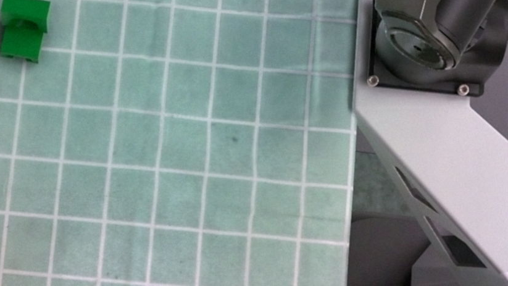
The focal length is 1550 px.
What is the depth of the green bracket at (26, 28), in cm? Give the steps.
Actual size ≈ 3.8 cm
Endpoints: (2, 24), (47, 33)
Size in the image = √((47 - 2)² + (33 - 24)²) = 46 px
Distance = focal length · actual size / size in the image = 1550 · 3.8 / 46 = 128.0 cm
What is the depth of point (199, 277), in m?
1.237
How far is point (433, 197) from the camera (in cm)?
129.5
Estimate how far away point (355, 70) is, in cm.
128.7
